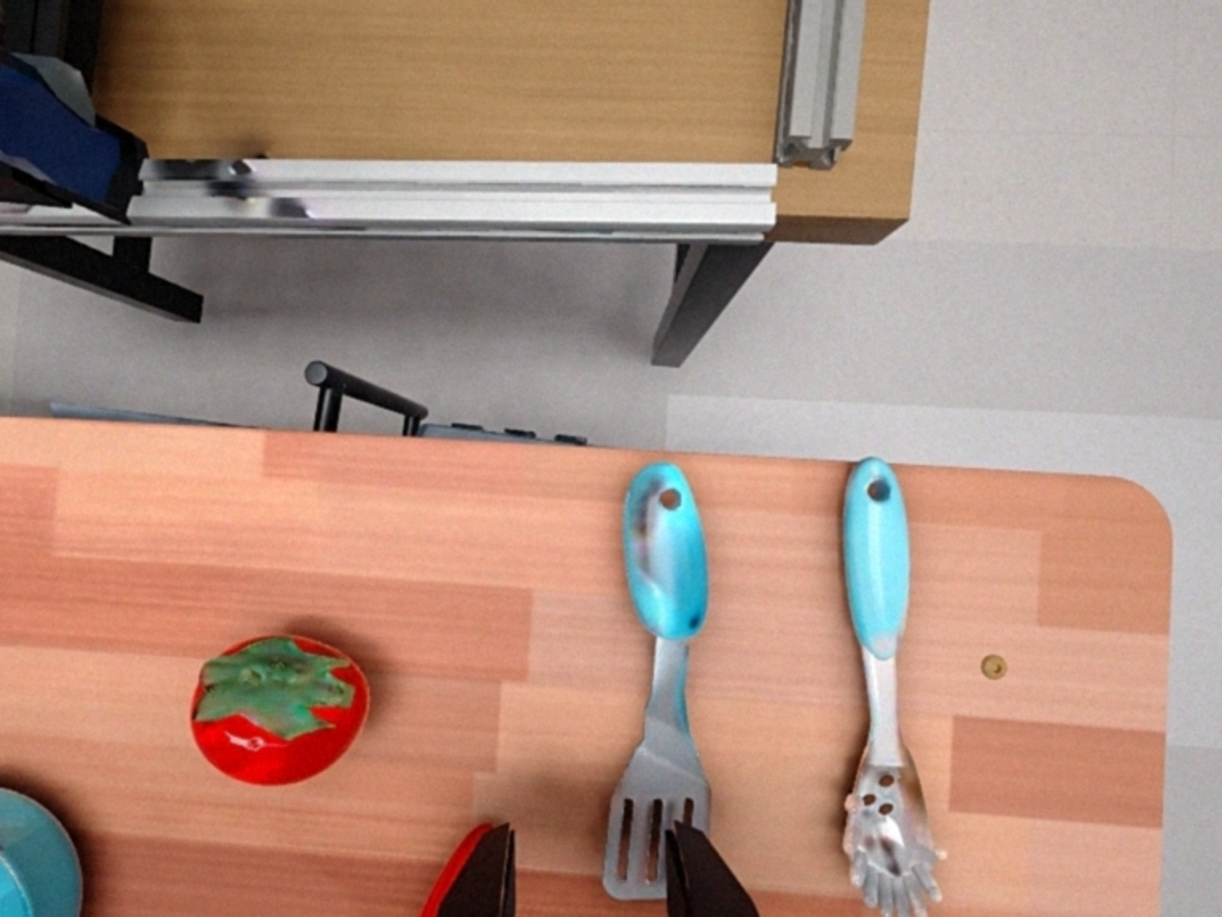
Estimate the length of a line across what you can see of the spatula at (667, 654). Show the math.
True size ~ 12.5 cm
Edges: (653, 899), (678, 468)
Size in the image = sqrt((678 - 653)**2 + (899 - 468)**2) = 432 px
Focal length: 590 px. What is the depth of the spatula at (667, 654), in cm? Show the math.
Distance from the camera = focal length * true size / size in the image = 590 * 12.5 / 432 = 17.1 cm
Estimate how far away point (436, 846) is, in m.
0.187
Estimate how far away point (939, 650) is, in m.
0.182
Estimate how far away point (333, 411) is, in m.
0.344
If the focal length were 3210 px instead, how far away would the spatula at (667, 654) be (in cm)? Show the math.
Distance from the camera = focal length * true size / size in the image = 3210 * 12.5 / 432 = 92.9 cm
